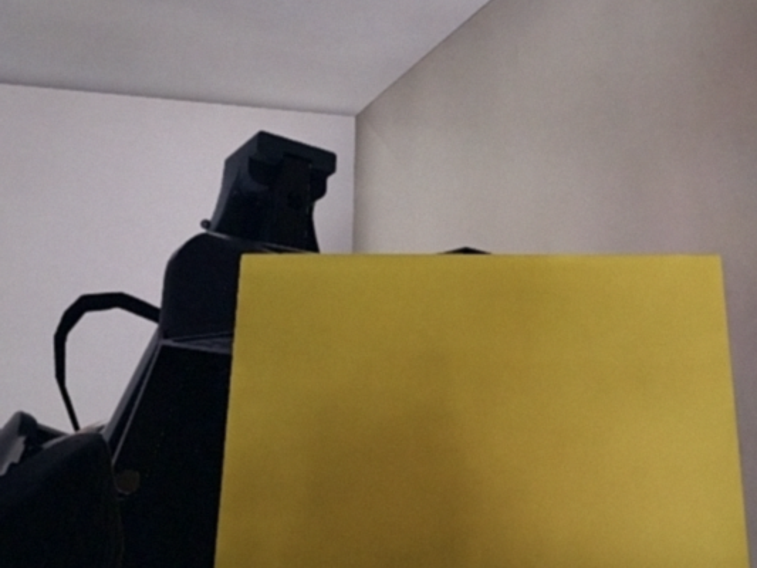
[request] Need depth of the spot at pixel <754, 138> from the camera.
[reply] Estimated at 0.312 meters.
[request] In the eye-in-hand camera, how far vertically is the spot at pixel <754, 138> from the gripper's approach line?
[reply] Offset is 0.008 meters up.
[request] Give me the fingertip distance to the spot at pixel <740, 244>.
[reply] About 0.225 meters straight-line.
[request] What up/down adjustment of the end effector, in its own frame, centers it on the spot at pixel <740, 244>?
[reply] The gripper should go 0.031 meters down.
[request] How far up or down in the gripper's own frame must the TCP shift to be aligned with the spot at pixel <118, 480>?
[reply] Shift 0.016 meters down.
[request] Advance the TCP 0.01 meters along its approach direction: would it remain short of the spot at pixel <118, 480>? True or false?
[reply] true
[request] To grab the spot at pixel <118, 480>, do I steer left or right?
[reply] That's left.
